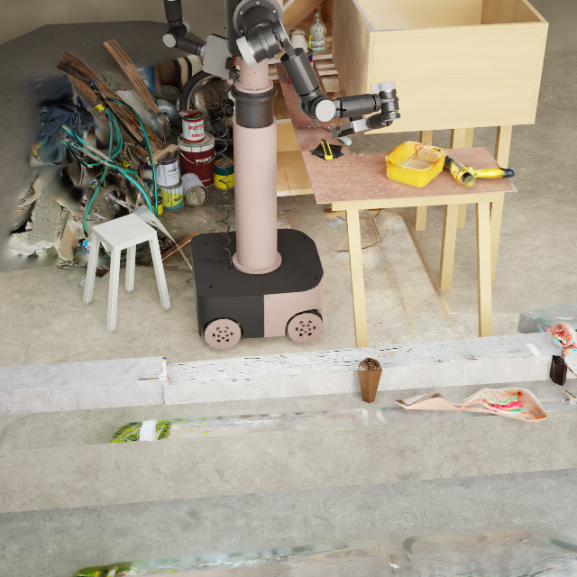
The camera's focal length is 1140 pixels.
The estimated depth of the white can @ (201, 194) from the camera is 5.28 meters.
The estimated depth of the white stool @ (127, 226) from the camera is 4.44 meters.
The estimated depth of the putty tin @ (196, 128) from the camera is 5.31 meters.
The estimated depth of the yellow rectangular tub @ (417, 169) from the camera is 3.89 meters.
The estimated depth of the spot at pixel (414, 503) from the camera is 3.43 meters.
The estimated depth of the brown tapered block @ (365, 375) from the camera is 3.40 meters.
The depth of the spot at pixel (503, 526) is 3.35 meters.
